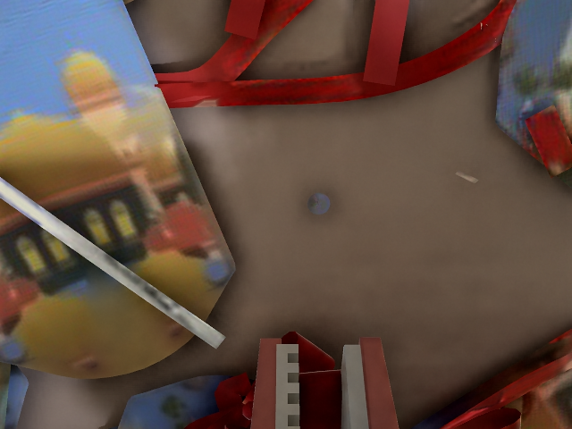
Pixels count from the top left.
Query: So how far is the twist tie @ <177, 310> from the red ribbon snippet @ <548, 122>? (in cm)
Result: It's about 8.8 centimeters.
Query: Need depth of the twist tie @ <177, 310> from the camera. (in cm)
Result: That's 13.7 centimeters.
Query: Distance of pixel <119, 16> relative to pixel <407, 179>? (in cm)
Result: I'd say 6.8 centimeters.
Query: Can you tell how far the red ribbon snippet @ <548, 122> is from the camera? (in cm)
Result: That's 12.7 centimeters.
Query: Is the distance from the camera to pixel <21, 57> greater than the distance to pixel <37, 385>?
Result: Nope
